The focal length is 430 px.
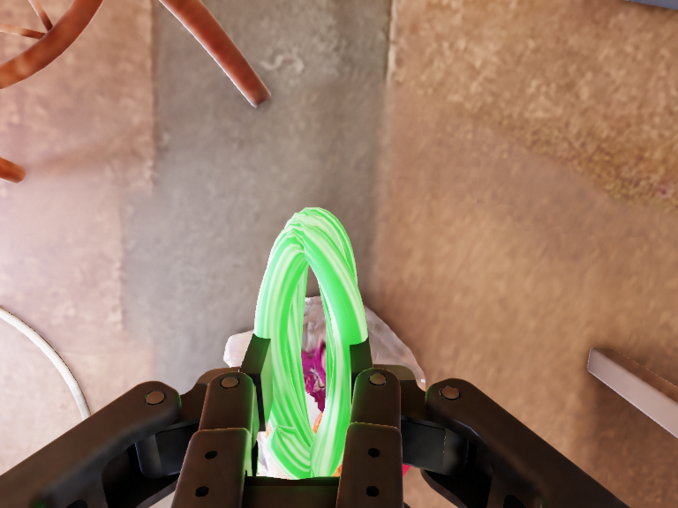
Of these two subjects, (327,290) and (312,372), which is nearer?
(327,290)

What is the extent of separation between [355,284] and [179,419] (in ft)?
0.208

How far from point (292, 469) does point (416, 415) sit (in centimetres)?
5.6

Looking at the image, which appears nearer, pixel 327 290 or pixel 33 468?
pixel 33 468

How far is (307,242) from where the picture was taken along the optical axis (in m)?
0.136

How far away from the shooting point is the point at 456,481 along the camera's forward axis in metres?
0.112

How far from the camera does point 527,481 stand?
0.087 meters

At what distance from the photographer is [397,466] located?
84mm

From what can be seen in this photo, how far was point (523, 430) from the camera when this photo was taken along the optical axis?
0.098m

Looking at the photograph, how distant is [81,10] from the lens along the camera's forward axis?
27.5 cm

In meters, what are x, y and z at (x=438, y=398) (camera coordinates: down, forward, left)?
(0.036, 0.108, -0.025)

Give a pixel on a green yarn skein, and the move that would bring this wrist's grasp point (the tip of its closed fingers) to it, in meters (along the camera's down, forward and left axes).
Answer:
[299,240], offset (-0.036, -0.026, 0.003)

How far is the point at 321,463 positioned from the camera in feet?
0.470

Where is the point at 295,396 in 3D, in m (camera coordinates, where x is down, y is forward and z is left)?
(0.050, 0.151, 0.015)

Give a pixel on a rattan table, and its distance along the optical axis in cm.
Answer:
(52, 47), 27.9 cm

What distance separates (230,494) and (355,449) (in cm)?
2.5

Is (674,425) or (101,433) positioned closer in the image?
(101,433)

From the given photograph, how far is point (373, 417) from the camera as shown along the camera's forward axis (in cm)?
10.2
